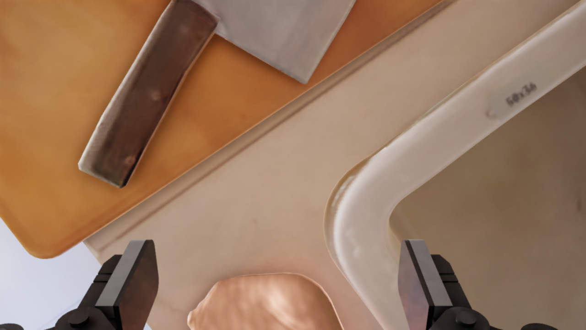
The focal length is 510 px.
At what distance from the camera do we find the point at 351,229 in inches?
13.60

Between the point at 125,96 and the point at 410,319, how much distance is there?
0.232 metres

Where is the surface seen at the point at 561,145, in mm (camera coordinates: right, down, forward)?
(270, -19, 507)

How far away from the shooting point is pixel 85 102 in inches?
13.28

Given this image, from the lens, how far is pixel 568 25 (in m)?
0.335

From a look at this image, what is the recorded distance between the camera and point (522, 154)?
0.503 m

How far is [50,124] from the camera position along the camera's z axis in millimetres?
336

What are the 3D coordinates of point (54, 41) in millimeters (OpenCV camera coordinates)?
(-157, -81, 332)

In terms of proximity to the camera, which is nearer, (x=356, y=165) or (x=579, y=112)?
(x=356, y=165)

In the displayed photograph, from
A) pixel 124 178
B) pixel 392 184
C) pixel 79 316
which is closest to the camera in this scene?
pixel 79 316

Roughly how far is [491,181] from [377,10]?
0.237m

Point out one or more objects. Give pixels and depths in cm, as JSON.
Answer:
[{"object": "steel cleaver", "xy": [260, 34], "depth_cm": 33.8}]

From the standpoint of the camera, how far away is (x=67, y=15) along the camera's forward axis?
332mm

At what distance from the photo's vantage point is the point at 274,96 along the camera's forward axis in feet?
1.150

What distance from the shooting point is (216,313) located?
35.4 cm

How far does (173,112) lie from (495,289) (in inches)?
14.45

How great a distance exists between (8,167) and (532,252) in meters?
0.473
